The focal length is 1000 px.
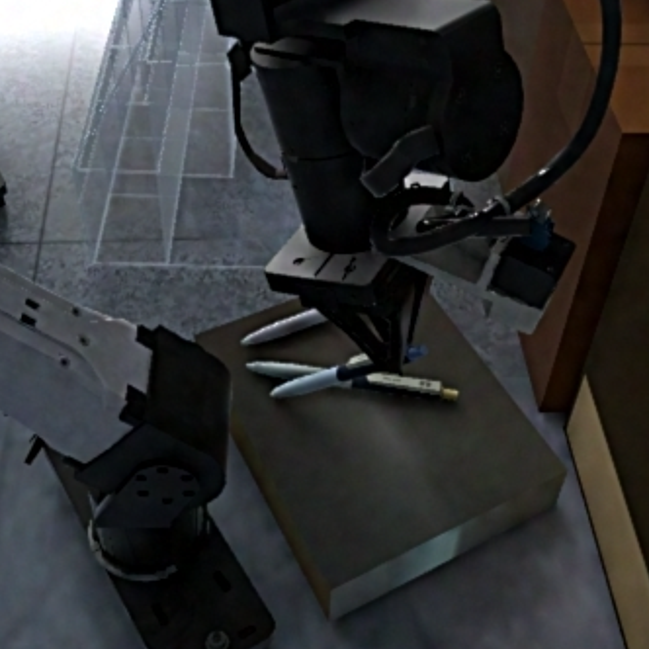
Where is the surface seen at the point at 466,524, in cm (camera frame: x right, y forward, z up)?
(8.9, 61.7, -12.4)

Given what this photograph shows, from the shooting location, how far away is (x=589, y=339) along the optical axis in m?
0.67

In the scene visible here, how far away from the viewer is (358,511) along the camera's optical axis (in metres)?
0.62

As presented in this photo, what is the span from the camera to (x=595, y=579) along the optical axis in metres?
0.63

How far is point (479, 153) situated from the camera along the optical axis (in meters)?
0.42

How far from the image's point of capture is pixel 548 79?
682 millimetres

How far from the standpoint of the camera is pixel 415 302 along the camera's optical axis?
1.832 ft

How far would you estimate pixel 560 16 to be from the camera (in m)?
0.65

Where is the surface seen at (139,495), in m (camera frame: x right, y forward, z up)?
(-0.095, 0.524, -0.088)

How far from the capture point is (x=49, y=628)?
0.60 m

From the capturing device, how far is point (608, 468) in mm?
622
